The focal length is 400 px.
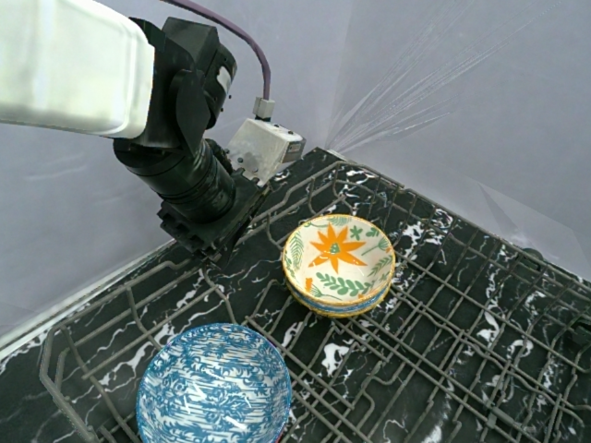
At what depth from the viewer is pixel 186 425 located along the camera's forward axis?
1.109 feet

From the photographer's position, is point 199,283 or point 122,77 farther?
point 199,283

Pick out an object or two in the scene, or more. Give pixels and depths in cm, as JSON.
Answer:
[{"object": "cream bowl", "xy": [355, 254], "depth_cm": 48.5}]

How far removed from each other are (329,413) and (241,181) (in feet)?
0.81

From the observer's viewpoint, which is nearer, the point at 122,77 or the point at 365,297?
the point at 122,77

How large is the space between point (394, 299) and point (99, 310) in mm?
355

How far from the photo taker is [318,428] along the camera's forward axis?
38.9 centimetres

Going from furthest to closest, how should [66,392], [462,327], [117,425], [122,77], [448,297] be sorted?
[448,297], [462,327], [66,392], [117,425], [122,77]

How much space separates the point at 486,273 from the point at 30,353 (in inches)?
22.39

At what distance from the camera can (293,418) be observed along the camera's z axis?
39.4 centimetres

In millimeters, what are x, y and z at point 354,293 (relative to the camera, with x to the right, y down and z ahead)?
(67, 82, 454)

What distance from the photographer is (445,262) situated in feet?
1.89

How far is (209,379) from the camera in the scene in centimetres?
36.5

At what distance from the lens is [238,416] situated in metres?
0.35

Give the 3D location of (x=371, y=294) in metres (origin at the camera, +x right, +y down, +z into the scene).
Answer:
(0.077, 0.074, 0.402)

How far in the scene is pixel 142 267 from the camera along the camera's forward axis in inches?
20.07

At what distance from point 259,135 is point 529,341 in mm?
415

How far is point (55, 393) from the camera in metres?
0.29
